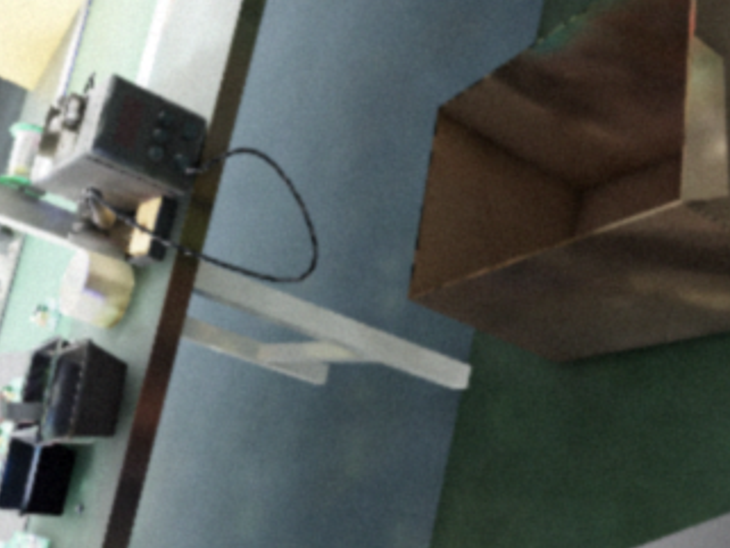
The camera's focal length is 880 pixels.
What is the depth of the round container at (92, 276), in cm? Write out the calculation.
Real span ≈ 8.1 cm
Opposite edges: (85, 322), (107, 257)
Span in pixels = sqrt((107 - 85)^2 + (322 - 257)^2) = 69 px
Depth = focal length * real span / span in pixels = 880 * 8.1 / 69 = 103.3 cm
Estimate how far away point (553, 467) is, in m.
1.326
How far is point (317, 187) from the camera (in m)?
2.110
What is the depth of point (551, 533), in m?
1.298
